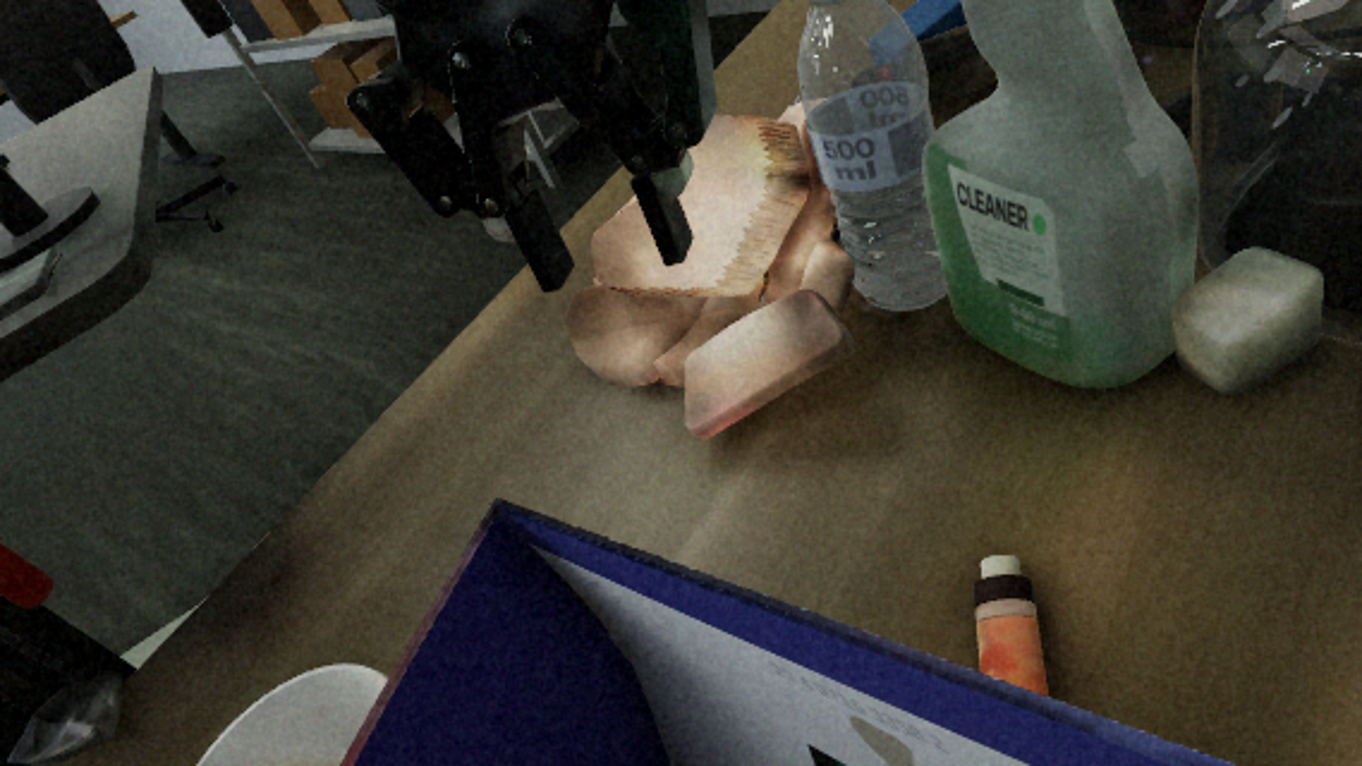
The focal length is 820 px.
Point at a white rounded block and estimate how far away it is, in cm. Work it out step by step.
Pixel: (1221, 312)
Opposite edges: (1215, 270), (1283, 365)
Size in the image = sqrt((1283 - 1215)**2 + (365 - 270)**2) = 117 px
Actual size ~ 5.1 cm
Distance = focal length * actual size / size in the image = 820 * 5.1 / 117 = 35.7 cm
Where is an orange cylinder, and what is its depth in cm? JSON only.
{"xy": [1001, 602], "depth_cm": 32.3}
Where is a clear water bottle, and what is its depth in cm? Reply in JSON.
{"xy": [870, 154], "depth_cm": 41.7}
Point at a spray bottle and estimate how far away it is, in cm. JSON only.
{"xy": [1059, 233], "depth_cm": 34.3}
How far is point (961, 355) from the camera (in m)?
0.445
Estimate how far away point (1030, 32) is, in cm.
31.4
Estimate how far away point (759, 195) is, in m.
0.471
